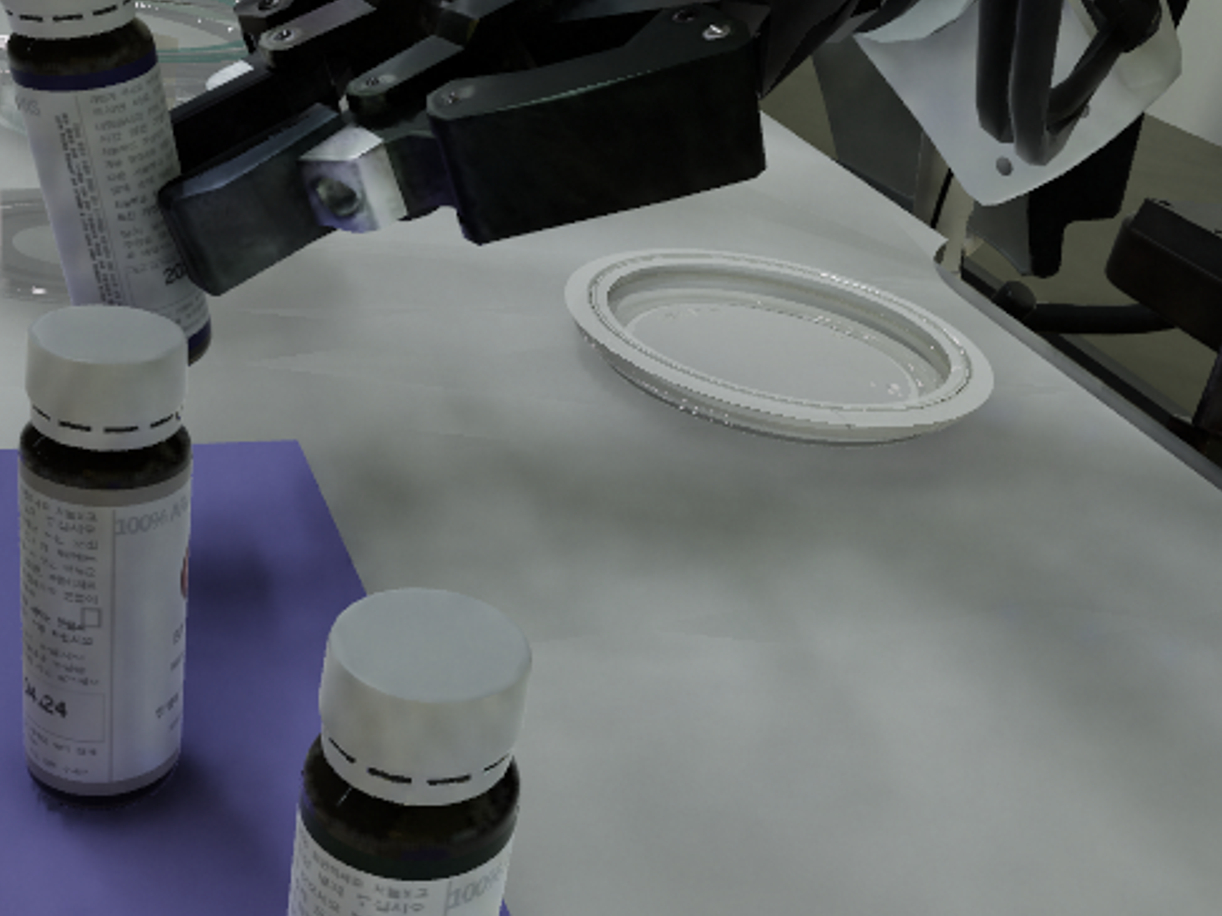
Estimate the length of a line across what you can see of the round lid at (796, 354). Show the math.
Real span ≈ 12.8 cm
Edge pixels: (564, 297), (983, 401)
Apparent span = sqrt((983 - 564)^2 + (401 - 297)^2) = 432 px
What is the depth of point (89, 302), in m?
0.263
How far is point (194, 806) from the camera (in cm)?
23.5
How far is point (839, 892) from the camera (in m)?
0.247
